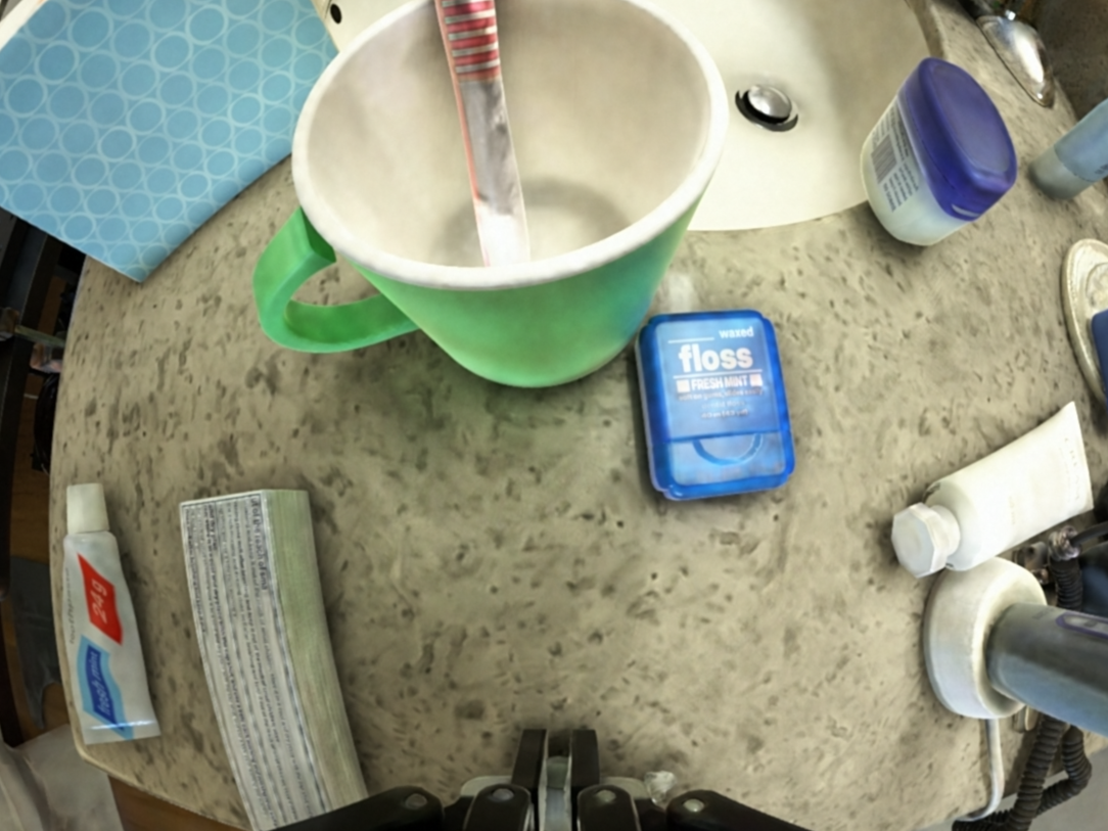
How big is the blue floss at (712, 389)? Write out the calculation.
True size: about 5.1 cm
Edge pixels: (703, 310), (726, 494)
Apparent size = sqrt((726 - 703)^2 + (494 - 310)^2) = 185 px
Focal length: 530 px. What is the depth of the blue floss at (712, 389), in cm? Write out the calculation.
Depth = focal length * true size / apparent size = 530 * 5.1 / 185 = 14.6 cm
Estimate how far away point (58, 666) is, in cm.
94.3
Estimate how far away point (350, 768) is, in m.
0.14
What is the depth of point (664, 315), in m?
0.14
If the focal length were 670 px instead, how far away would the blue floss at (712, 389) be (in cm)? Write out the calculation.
Depth = focal length * true size / apparent size = 670 * 5.1 / 185 = 18.5 cm
